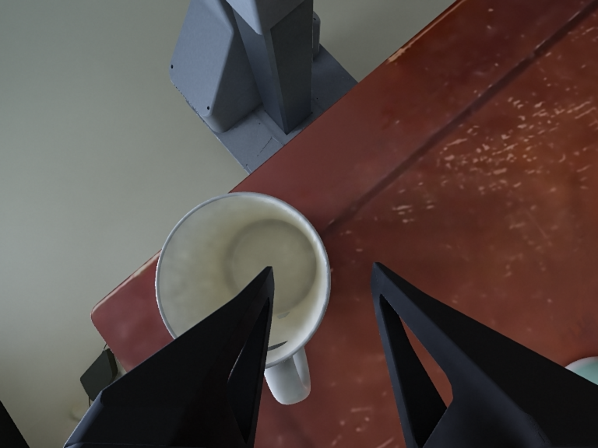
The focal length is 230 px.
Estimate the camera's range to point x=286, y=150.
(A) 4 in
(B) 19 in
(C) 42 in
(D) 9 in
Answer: D
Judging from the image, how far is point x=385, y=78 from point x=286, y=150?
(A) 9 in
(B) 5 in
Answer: B
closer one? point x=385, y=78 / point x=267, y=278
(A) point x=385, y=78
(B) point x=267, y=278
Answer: B
